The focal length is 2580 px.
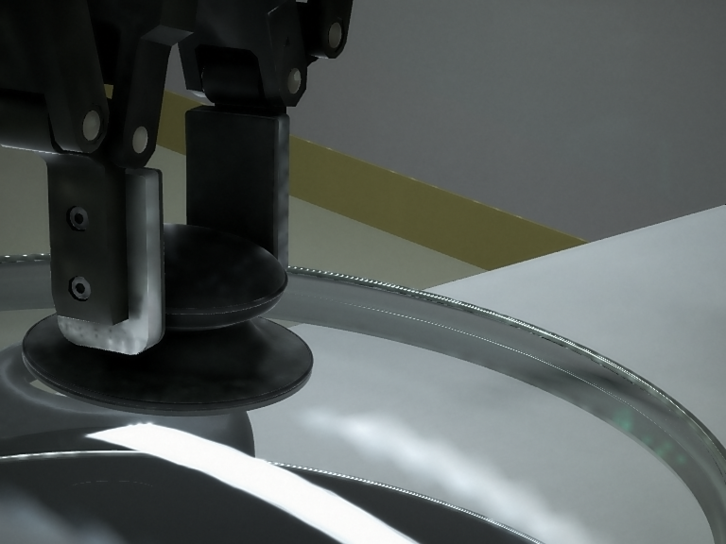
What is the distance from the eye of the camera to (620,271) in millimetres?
1168

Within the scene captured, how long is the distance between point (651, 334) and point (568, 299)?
49 mm

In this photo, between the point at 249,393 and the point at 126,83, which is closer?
the point at 126,83

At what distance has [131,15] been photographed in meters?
0.484

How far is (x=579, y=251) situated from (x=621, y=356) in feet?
0.433

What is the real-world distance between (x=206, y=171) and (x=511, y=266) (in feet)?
2.052

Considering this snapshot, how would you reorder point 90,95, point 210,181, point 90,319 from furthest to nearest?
point 210,181 → point 90,319 → point 90,95

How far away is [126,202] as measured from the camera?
19.51 inches

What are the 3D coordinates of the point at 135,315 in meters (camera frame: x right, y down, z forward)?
(-0.044, 0.009, 0.501)

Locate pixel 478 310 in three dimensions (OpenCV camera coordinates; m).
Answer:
(0.029, 0.009, 0.635)

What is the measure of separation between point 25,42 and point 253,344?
9.7 centimetres

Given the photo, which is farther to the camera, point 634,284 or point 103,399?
point 634,284

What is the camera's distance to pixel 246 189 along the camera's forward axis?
54.1cm

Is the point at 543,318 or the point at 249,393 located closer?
the point at 249,393

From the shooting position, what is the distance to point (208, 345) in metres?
0.519

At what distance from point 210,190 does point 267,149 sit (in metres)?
0.017

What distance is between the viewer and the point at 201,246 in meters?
0.523

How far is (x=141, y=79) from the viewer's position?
486 millimetres

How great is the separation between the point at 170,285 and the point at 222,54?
5.8 cm

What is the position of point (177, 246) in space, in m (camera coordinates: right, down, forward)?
(-0.038, -0.005, 0.521)

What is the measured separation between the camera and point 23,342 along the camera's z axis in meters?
0.531

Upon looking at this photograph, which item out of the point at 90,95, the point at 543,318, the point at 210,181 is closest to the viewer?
the point at 90,95

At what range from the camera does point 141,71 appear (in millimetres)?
486
